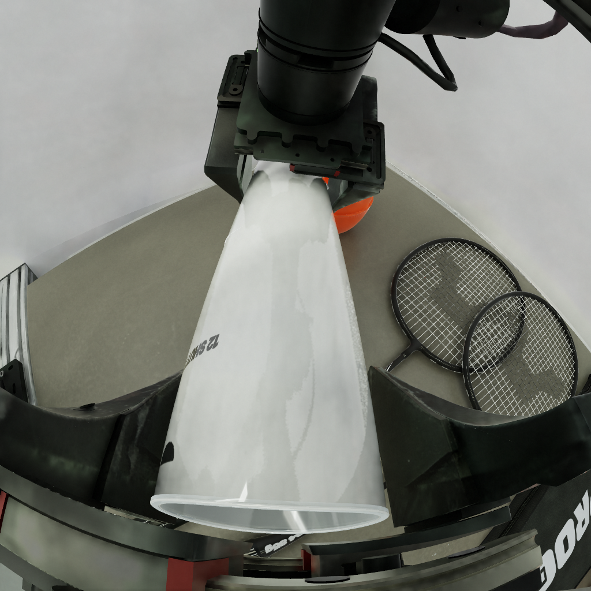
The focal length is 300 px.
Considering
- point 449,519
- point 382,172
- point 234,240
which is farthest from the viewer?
point 382,172

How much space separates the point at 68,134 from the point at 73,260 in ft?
0.67

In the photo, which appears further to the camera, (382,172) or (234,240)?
(382,172)

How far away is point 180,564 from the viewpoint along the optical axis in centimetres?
1.9

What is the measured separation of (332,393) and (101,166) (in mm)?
514

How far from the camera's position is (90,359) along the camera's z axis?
0.30 meters

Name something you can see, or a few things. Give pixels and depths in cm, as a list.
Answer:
- white shuttlecock tube (290, 333): 7.8 cm

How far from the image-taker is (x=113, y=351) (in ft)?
1.02

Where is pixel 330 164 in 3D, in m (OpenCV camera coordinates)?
(0.020, -0.075, 0.158)

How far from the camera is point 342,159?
161 mm

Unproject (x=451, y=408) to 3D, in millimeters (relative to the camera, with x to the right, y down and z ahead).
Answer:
(49, 36, 80)

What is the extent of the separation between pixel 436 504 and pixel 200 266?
0.38 m

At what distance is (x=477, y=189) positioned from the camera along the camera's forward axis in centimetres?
43.9

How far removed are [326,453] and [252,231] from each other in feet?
0.30

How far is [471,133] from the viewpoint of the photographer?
0.39 m

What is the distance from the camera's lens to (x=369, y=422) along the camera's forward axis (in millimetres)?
72

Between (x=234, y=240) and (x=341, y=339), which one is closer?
(x=341, y=339)

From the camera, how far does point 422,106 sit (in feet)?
1.44
